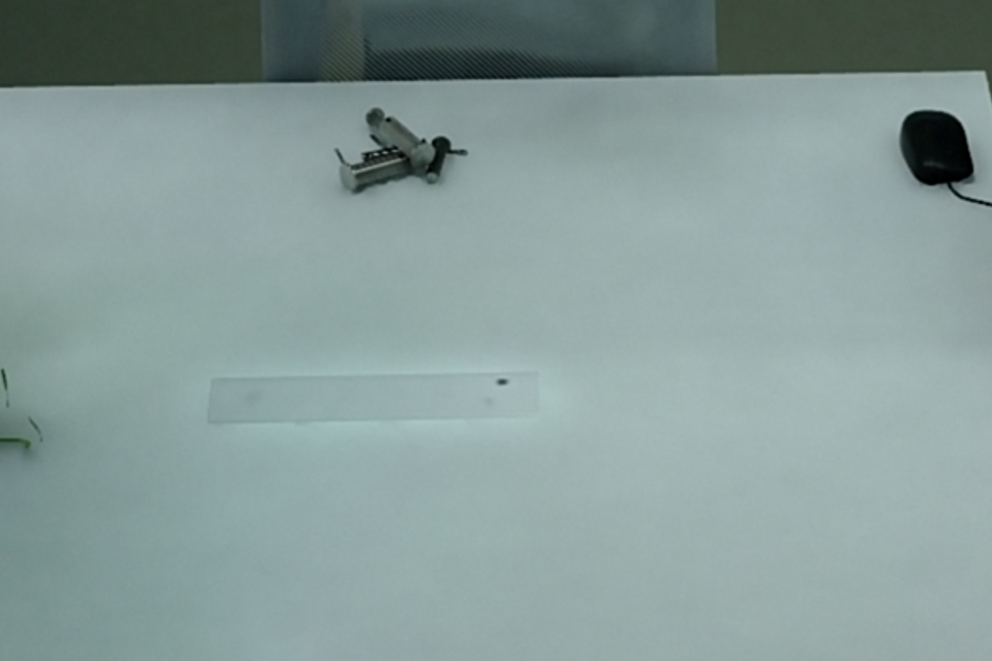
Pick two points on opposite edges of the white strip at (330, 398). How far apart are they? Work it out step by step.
Real size ~ 29.1 cm
Endpoints: (209, 401), (539, 394)
Apparent size = sqrt((539 - 209)**2 + (401 - 394)**2) = 330 px
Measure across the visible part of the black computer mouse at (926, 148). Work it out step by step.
Real size ~ 6.4 cm
Endpoints: (902, 154), (966, 139)
Apparent size = sqrt((966 - 902)**2 + (154 - 139)**2) = 66 px
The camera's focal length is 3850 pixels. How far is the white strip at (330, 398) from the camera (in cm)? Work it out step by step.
Distance = focal length * real size / apparent size = 3850 * 29.1 / 330 = 339.5 cm
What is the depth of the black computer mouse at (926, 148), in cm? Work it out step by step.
Distance = focal length * real size / apparent size = 3850 * 6.4 / 66 = 373.3 cm
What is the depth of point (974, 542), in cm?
322.9
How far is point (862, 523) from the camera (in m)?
3.250
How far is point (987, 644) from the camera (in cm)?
310.7
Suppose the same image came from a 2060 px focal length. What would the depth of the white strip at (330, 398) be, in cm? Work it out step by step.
Distance = focal length * real size / apparent size = 2060 * 29.1 / 330 = 181.7 cm
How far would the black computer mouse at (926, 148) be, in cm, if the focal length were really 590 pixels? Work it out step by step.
Distance = focal length * real size / apparent size = 590 * 6.4 / 66 = 57.2 cm
